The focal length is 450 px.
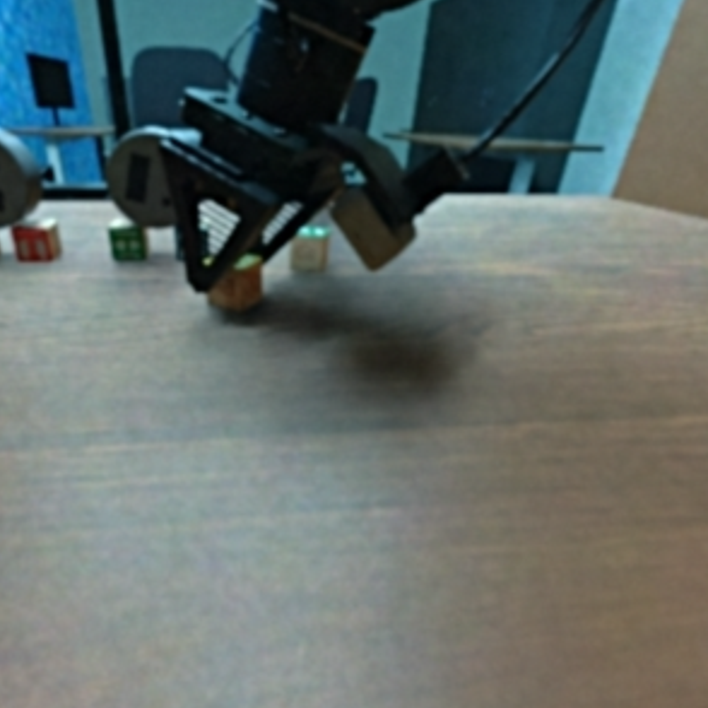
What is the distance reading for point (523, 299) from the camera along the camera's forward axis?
14.50 inches

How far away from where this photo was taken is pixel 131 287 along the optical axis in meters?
0.31

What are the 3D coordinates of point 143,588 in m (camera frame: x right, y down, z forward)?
(-0.062, 0.066, 0.111)

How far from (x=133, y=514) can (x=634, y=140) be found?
3.162 ft

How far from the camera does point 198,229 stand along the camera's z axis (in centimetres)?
24.8

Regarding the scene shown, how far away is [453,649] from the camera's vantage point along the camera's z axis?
0.381 ft

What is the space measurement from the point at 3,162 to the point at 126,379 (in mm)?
248

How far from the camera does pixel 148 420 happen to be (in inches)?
6.96

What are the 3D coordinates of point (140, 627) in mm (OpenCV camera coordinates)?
(-58, 71, 102)

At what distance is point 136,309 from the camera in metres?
0.28

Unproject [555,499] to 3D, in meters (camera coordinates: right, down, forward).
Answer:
(0.063, 0.053, 0.173)

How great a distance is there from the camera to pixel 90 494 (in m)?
0.14

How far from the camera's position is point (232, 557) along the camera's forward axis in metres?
0.13

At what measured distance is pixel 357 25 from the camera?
0.22m
